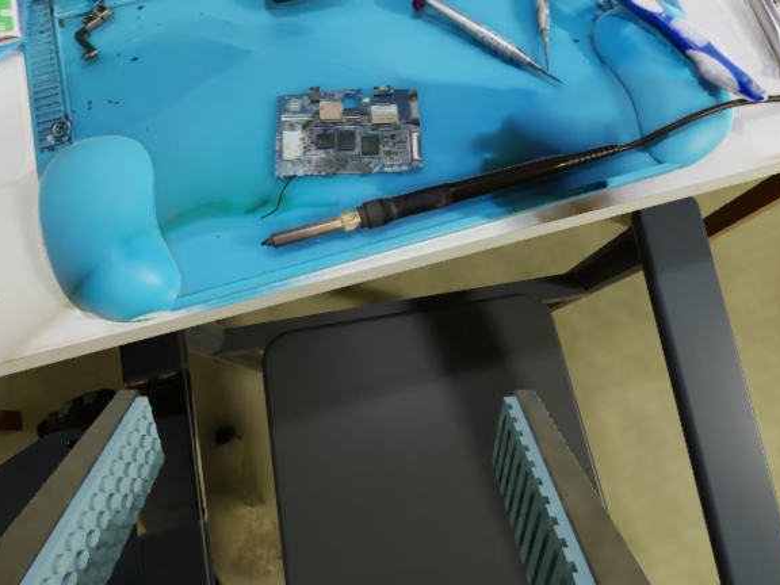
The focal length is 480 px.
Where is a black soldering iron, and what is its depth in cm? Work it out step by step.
Location: (415, 199)
Edge pixels: (262, 241), (616, 153)
Span in pixels = sqrt((616 - 262)^2 + (241 - 153)^2) = 365 px
True span ≈ 22.7 cm
Depth = focal length * true span / span in pixels = 480 * 22.7 / 365 = 29.9 cm
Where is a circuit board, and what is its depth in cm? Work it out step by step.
Location: (382, 132)
Edge pixels: (273, 156), (418, 111)
Span in pixels = sqrt((418 - 273)^2 + (156 - 111)^2) = 152 px
True span ≈ 9.9 cm
Depth = focal length * true span / span in pixels = 480 * 9.9 / 152 = 31.3 cm
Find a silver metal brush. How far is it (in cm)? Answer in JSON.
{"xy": [768, 25], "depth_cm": 33.0}
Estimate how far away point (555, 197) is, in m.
0.30
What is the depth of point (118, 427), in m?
0.11
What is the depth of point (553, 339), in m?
0.58
